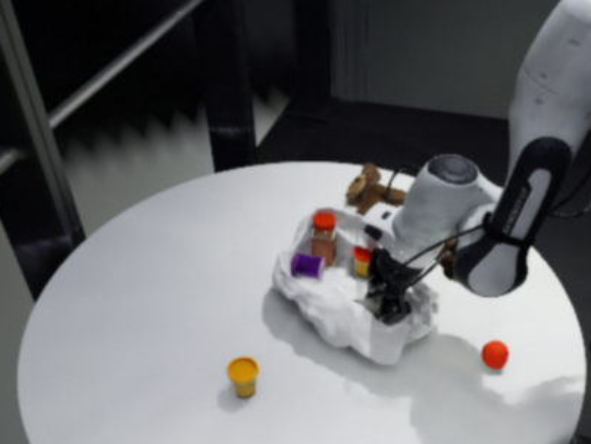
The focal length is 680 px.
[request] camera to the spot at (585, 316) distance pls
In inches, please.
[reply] Around 85.8in.
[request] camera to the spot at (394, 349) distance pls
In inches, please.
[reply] Around 43.4in.
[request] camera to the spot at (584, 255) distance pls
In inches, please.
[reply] Around 95.0in.
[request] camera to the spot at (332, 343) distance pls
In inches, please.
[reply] Around 45.9in.
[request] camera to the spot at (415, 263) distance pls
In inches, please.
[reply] Around 41.4in.
